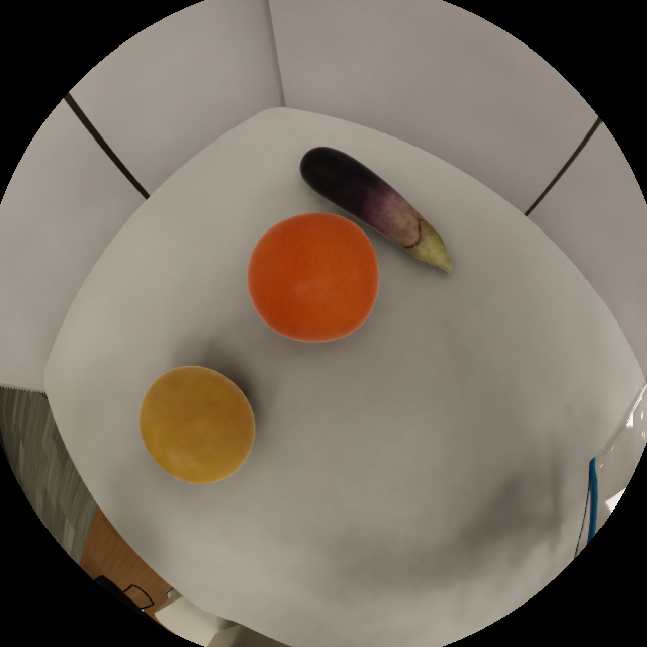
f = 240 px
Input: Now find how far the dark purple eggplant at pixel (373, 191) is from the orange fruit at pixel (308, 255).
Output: roughly 99mm
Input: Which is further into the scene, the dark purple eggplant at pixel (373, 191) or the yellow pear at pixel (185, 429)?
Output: The dark purple eggplant is deeper.
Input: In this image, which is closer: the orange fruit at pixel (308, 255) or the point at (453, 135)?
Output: That's the orange fruit at pixel (308, 255).
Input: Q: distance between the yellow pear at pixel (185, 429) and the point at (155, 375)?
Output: ~112mm
